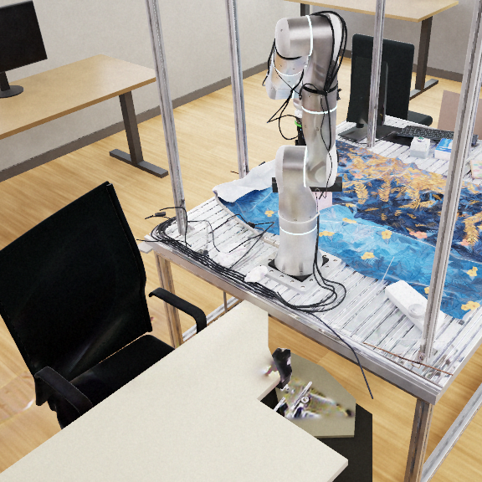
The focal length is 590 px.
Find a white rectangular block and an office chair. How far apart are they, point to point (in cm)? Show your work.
White rectangular block: at (396, 291), depth ≈ 185.8 cm
Office chair: at (71, 258), depth ≈ 184.8 cm
Difference in the image plane ≈ 102.9 cm
Depth difference = 185.8 − 184.8 = 1.0 cm
Distance = √(difference in the image plane² + depth difference²) = √(102.9² + 1.0²) = 102.9 cm
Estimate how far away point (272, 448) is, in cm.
146.8
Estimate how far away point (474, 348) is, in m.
1.707
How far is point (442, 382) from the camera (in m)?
1.587
